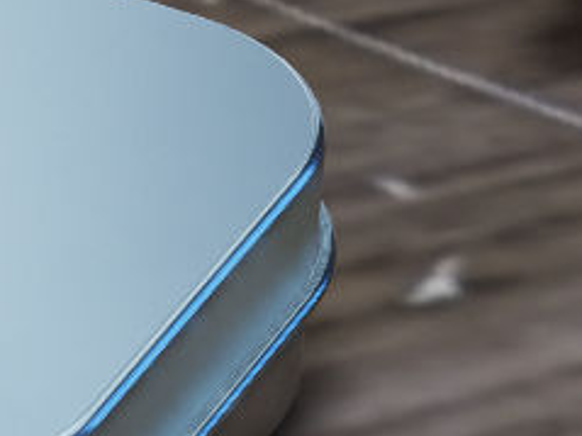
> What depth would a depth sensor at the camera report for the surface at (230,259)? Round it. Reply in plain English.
About 30 cm from the camera.
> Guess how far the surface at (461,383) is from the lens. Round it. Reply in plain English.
About 33 cm.
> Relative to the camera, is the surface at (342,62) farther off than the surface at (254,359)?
yep
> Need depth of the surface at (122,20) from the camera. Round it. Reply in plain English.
It's 33 cm away.
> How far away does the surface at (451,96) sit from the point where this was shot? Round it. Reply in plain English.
36 cm.
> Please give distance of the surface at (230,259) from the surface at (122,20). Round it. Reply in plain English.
3 cm or so.
